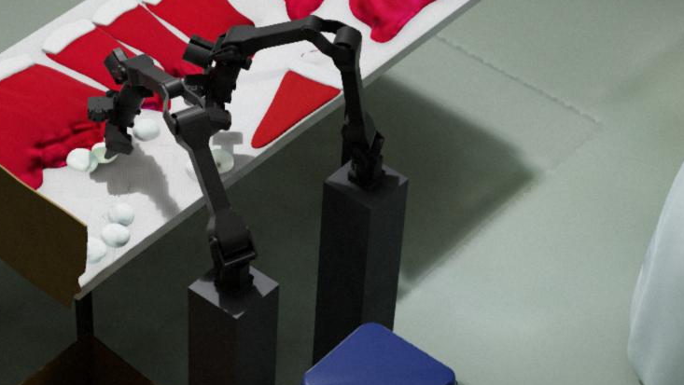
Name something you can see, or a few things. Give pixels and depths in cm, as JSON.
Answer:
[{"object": "white cotton ball", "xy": [85, 156], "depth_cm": 443.8}, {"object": "brown cardboard panel", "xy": [12, 212], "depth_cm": 416.4}]

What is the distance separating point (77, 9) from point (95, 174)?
0.620 metres

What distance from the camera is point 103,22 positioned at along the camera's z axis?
483.5cm

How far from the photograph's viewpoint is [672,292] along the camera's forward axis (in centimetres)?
457.7

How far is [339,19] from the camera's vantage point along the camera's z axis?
4919mm

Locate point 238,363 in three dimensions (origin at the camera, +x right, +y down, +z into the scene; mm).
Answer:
(-226, 373, 4245)

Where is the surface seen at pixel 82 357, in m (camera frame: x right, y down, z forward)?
(-0.606, 0.386, 4.543)

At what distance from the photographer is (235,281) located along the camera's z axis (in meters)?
4.163

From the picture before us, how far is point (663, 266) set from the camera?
4618 millimetres

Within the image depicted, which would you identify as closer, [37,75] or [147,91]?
[147,91]

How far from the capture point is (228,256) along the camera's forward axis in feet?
13.618

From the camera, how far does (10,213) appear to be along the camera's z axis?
13.697 ft

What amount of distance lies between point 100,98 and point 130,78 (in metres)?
0.147

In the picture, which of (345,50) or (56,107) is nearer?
(345,50)

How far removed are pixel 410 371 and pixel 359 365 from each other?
4.51 inches

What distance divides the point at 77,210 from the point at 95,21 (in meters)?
0.671

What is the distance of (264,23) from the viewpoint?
488.9 centimetres
